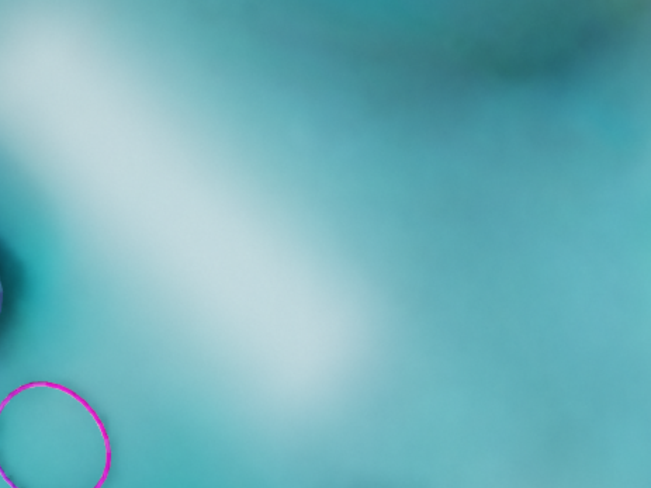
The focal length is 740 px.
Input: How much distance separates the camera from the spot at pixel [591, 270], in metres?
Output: About 0.173 metres
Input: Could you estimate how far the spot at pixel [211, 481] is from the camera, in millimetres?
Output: About 177 millimetres
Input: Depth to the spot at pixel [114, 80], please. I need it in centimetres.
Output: About 17.0 centimetres
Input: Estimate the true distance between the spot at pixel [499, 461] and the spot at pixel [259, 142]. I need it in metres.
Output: About 0.098 metres
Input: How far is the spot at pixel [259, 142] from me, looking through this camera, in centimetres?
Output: About 17.1 centimetres
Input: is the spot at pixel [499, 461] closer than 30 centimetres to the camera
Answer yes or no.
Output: Yes
